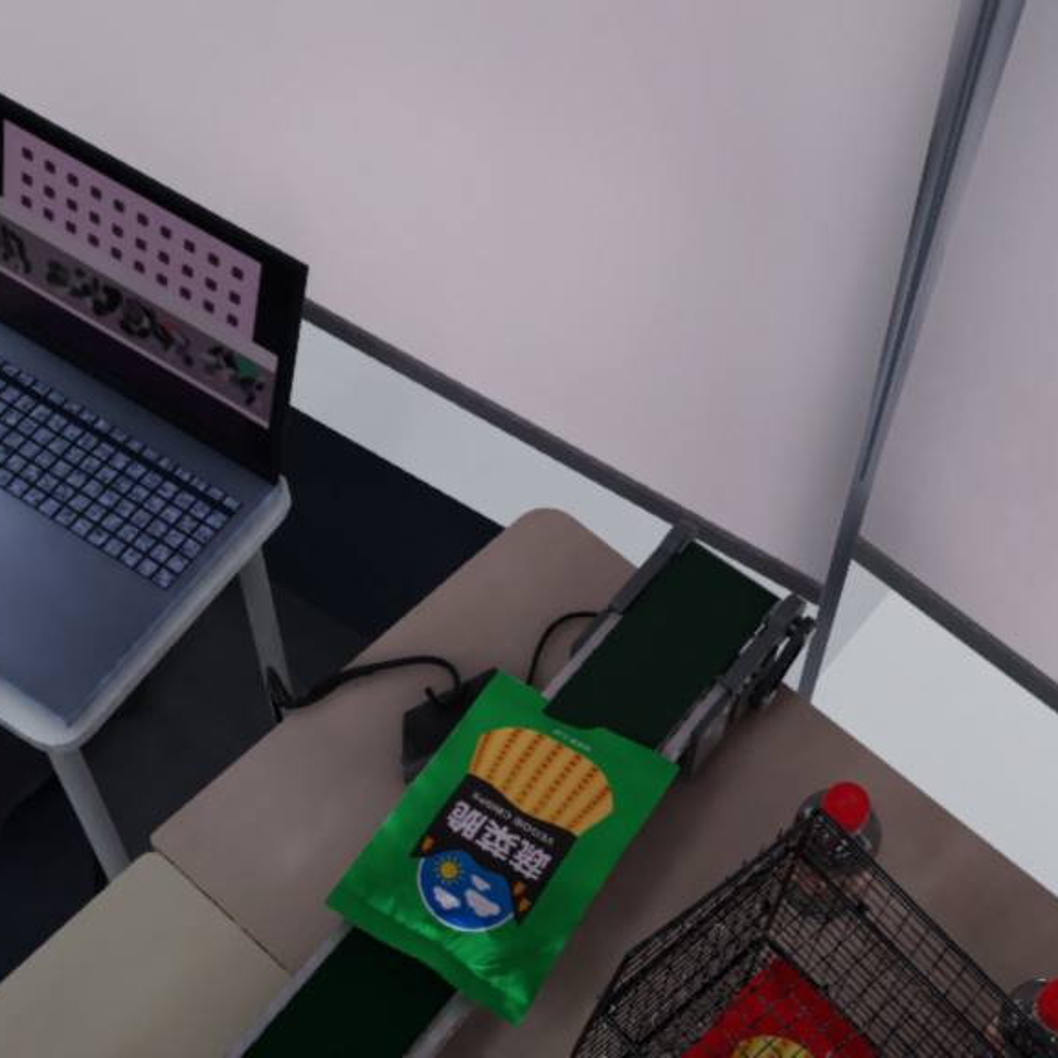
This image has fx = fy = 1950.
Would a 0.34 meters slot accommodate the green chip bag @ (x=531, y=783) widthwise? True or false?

True.

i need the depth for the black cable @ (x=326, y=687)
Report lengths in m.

Approximately 1.44 meters.

